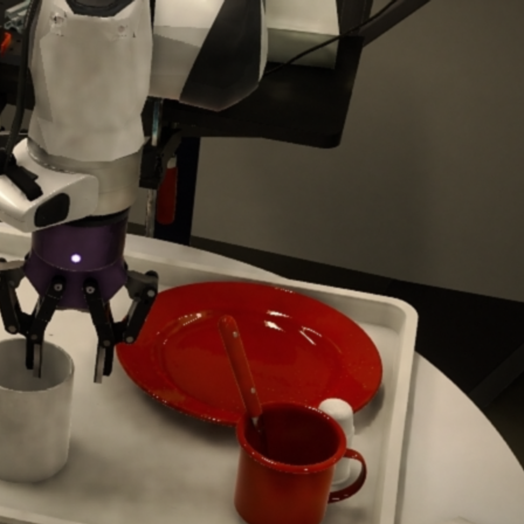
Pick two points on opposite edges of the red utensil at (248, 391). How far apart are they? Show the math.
Real size ≈ 12.0 cm
Edge pixels: (223, 316), (267, 447)
Apparent size = √((267 - 223)² + (447 - 316)²) = 138 px
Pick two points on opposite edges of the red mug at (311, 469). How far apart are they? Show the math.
Real size ≈ 11.3 cm
Edge pixels: (237, 467), (367, 471)
Apparent size = √((367 - 237)² + (471 - 467)²) = 130 px
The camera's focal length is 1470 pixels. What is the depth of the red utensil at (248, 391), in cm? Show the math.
Depth = focal length × real size / apparent size = 1470 × 12.0 / 138 = 127.8 cm
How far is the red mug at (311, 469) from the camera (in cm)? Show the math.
Depth = focal length × real size / apparent size = 1470 × 11.3 / 130 = 127.8 cm
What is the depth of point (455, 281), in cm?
303.5
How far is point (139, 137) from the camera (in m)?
1.107
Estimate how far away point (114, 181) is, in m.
1.100
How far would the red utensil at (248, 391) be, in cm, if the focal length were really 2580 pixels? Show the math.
Depth = focal length × real size / apparent size = 2580 × 12.0 / 138 = 224.3 cm
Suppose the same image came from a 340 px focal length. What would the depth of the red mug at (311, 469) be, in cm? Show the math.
Depth = focal length × real size / apparent size = 340 × 11.3 / 130 = 29.6 cm
